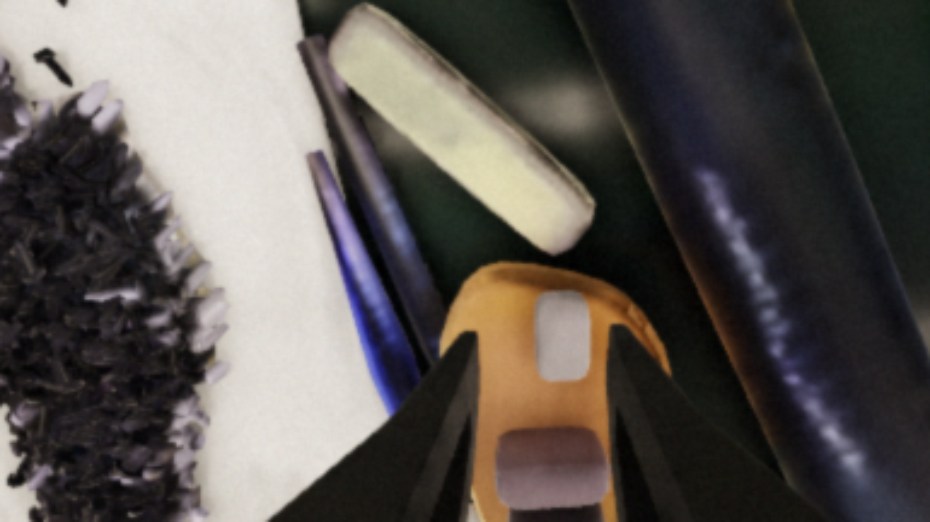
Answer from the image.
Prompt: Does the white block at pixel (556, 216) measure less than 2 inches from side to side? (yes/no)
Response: yes

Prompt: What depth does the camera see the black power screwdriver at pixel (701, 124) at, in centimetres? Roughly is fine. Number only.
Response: 10

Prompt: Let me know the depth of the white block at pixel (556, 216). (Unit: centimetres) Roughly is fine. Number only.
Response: 14

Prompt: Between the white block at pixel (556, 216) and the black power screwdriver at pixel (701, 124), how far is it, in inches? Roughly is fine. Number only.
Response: 2

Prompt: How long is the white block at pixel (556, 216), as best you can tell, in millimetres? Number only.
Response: 73

